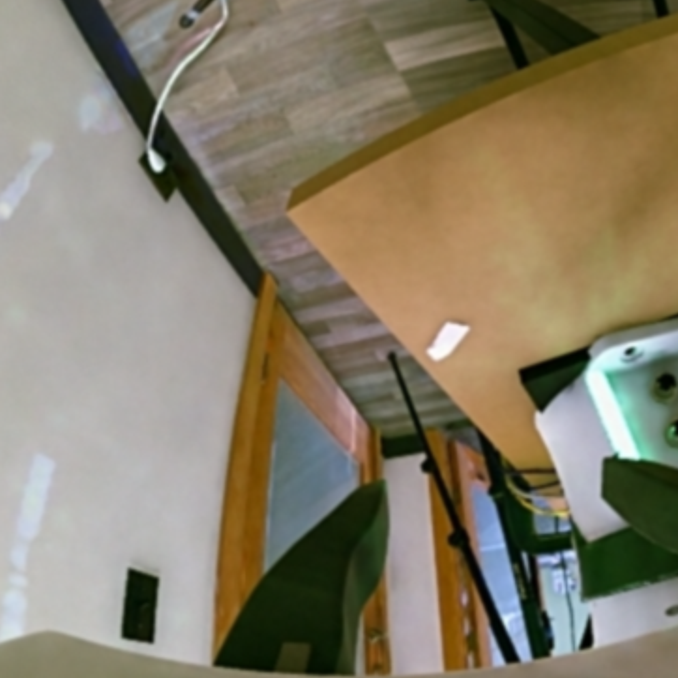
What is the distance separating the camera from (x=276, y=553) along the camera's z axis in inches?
40.62

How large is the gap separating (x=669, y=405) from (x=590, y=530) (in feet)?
0.296

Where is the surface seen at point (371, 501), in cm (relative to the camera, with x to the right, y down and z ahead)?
(0.8, 4.6, 12.3)

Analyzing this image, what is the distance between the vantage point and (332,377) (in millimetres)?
1666

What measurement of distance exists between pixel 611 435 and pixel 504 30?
0.713 m

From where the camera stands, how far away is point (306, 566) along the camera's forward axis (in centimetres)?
8.9

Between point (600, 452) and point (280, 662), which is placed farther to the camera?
point (600, 452)

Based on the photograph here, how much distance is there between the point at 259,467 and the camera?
41.25 inches

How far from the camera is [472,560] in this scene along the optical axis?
3.038 ft

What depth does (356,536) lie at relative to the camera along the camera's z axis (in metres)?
0.103

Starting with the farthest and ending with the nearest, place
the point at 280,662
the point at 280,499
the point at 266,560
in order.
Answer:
the point at 280,499
the point at 266,560
the point at 280,662

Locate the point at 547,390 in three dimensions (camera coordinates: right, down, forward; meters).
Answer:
(0.133, 0.034, 0.269)

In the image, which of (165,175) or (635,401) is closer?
(635,401)

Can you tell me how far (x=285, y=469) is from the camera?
1199 mm

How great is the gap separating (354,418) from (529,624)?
1170mm

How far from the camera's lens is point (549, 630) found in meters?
0.728

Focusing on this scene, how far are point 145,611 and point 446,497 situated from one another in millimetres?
761
